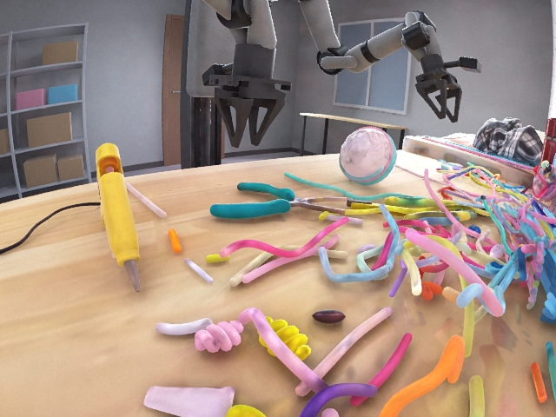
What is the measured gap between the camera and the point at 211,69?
1.255 ft

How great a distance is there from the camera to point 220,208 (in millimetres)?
299

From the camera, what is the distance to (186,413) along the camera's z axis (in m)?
0.098

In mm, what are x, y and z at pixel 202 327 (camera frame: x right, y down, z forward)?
(-46, 72, 153)

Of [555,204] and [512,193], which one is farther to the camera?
[512,193]

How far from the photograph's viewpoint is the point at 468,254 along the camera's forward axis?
19.1cm

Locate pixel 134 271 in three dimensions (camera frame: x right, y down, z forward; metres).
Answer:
(-0.101, 0.044, 0.173)

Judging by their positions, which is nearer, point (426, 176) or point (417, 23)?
point (426, 176)

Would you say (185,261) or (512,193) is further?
(512,193)

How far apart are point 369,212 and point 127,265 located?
281 millimetres

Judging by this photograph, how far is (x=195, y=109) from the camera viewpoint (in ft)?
2.313

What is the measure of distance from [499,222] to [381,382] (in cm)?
31.7

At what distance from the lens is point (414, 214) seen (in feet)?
1.029

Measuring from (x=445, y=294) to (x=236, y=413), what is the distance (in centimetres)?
14.0

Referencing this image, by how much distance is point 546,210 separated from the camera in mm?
273

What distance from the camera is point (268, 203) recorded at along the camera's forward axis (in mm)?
314

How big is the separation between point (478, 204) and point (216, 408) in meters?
0.501

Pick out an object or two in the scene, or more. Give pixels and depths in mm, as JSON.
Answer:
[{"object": "teal handled pliers", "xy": [252, 209], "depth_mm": 303}, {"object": "scattered strands", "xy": [467, 294], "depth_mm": 102}, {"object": "striped plastic ball", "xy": [362, 147], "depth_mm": 436}, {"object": "cream strand", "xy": [262, 255], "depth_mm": 229}]
